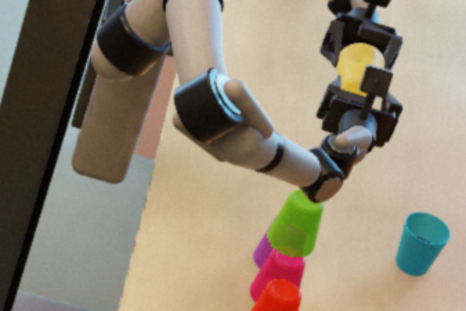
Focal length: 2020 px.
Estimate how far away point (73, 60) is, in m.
3.171
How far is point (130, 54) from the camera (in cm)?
297.6
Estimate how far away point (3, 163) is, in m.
3.303
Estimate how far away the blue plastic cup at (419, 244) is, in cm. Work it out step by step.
Real size: about 10.6 cm
Endpoints: (405, 273), (434, 215)
Size in pixels = sqrt((434 - 405)^2 + (273 - 215)^2) = 65 px
Distance = focal length * real size / size in pixels = 2020 * 10.6 / 65 = 329.4 cm
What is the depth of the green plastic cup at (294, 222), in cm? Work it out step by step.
Real size: about 6.9 cm
Endpoints: (278, 213), (316, 236)
Size in pixels = sqrt((316 - 278)^2 + (236 - 213)^2) = 44 px
Distance = focal length * real size / size in pixels = 2020 * 6.9 / 44 = 316.8 cm
